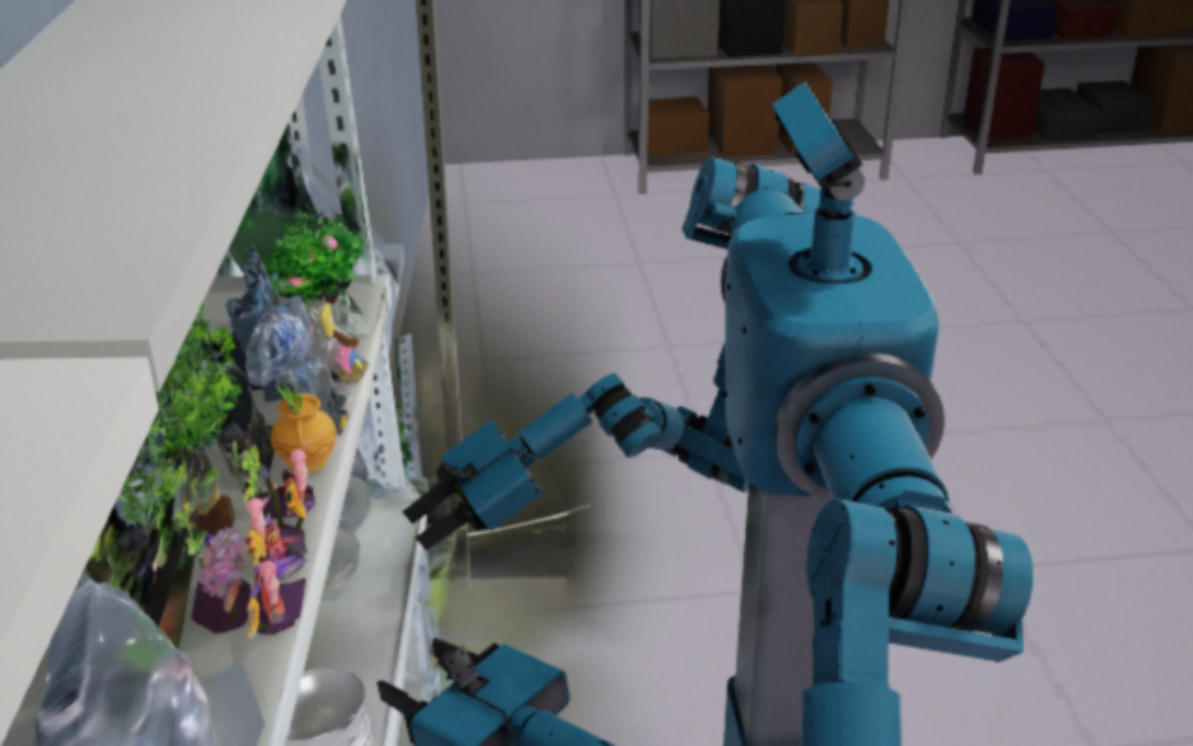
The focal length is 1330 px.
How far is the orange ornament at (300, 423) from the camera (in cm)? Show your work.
Physical size ≈ 6.4 cm
Edges: (276, 421), (335, 426)
Apparent size = √((335 - 276)² + (426 - 421)²) = 59 px
Depth = focal length × physical size / apparent size = 1330 × 6.4 / 59 = 144.3 cm
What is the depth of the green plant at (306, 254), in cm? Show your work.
Physical size ≈ 10.9 cm
Edges: (274, 245), (352, 268)
Apparent size = √((352 - 274)² + (268 - 245)²) = 81 px
Depth = focal length × physical size / apparent size = 1330 × 10.9 / 81 = 179.0 cm
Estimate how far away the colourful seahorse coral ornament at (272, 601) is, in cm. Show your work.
Physical size ≈ 4.9 cm
Edges: (254, 598), (301, 606)
Apparent size = √((301 - 254)² + (606 - 598)²) = 48 px
Depth = focal length × physical size / apparent size = 1330 × 4.9 / 48 = 135.8 cm
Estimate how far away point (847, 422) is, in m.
1.311
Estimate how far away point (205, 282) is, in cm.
100.5
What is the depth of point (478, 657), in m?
1.398
